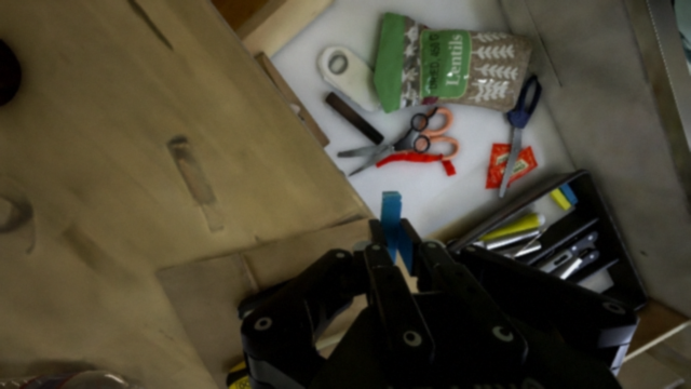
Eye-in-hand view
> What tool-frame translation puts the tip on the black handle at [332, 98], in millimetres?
Left 42 mm, then up 103 mm, then forward 228 mm
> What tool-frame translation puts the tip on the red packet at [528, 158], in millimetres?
Right 286 mm, then up 12 mm, then forward 250 mm
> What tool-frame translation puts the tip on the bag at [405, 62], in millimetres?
Right 61 mm, then up 151 mm, then forward 226 mm
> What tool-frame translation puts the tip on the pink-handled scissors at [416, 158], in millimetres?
Right 91 mm, then up 15 mm, then forward 237 mm
